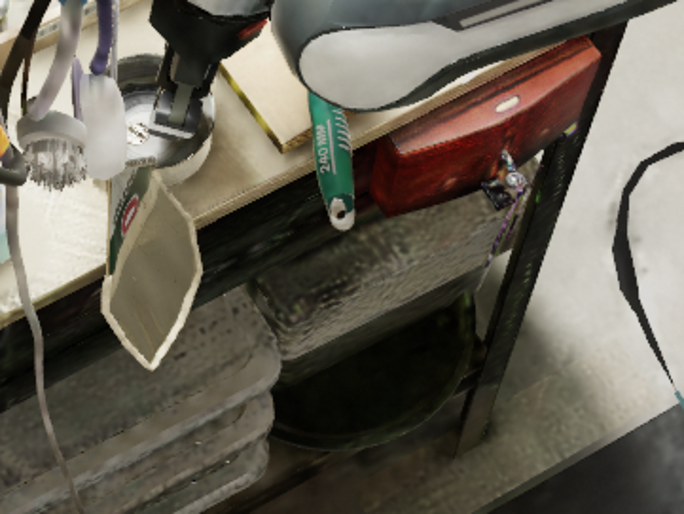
If I'm looking through this camera, how far away is the hanging pentagonal packaging at (x=148, y=251)?
Answer: 164 centimeters
What distance separates pixel (x=232, y=353) from the camera?
Answer: 206 centimeters
Taking 100 centimeters as the threshold, is pixel (x=565, y=422) beyond it from the camera?
Answer: Yes
Give me the range from the camera to pixel (x=429, y=340).
Answer: 238 centimeters
